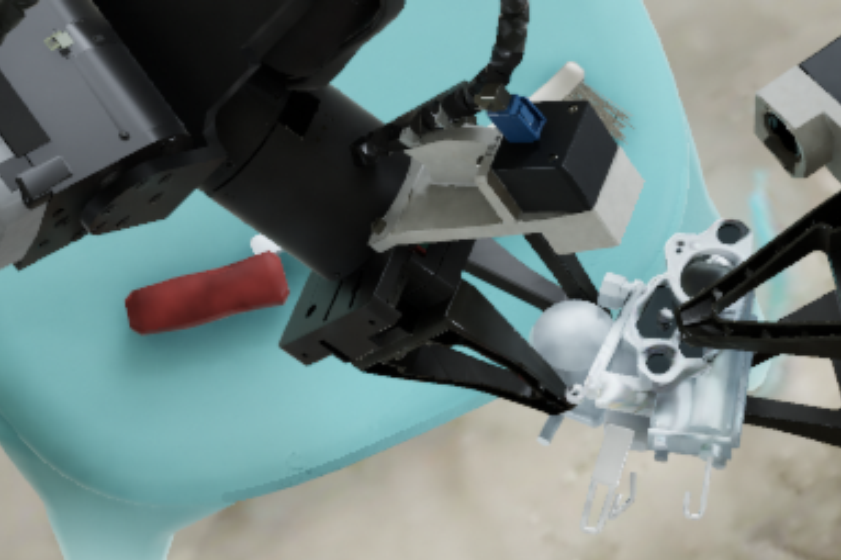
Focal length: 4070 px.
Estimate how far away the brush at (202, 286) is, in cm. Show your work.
Physical size ≈ 6.6 cm
Opposite edges: (125, 306), (282, 266)
Apparent size = √((282 - 125)² + (306 - 266)²) = 162 px
Depth = focal length · physical size / apparent size = 4070 · 6.6 / 162 = 165.8 cm
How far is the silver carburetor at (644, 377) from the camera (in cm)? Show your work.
Physical size ≈ 6.8 cm
Opposite edges: (566, 385), (750, 368)
Apparent size = √((750 - 566)² + (385 - 368)²) = 185 px
Depth = focal length · physical size / apparent size = 4070 · 6.8 / 185 = 149.6 cm
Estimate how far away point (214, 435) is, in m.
1.674
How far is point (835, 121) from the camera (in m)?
1.491
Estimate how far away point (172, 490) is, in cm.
167.8
